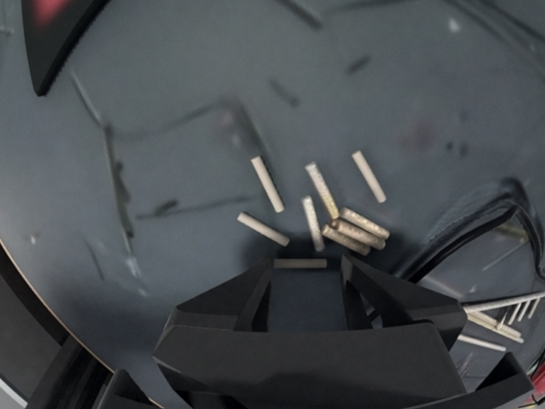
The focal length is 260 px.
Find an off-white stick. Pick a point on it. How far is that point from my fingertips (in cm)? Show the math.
Where the fingertips would meet: pixel (306, 264), depth ≈ 13.8 cm
Off-white stick: pixel (258, 163), depth ≈ 11.4 cm
Forward = object depth − fingertip depth = 11.4 − 13.8 = -2.4 cm
Right of the fingertips ≈ -2.3 cm
Down from the fingertips ≈ -4.9 cm
Total distance = √(forward² + right² + down²) = √((-2.4)² + (-2.3)² + (-4.9)²) = 5.9 cm
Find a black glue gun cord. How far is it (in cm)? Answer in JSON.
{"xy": [468, 238], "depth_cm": 11.0}
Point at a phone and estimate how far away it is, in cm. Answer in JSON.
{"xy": [67, 26], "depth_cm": 7.5}
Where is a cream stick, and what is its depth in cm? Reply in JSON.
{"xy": [505, 303], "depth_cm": 15.4}
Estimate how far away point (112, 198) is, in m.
0.12
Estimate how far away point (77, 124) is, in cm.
10.6
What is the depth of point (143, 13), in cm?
8.5
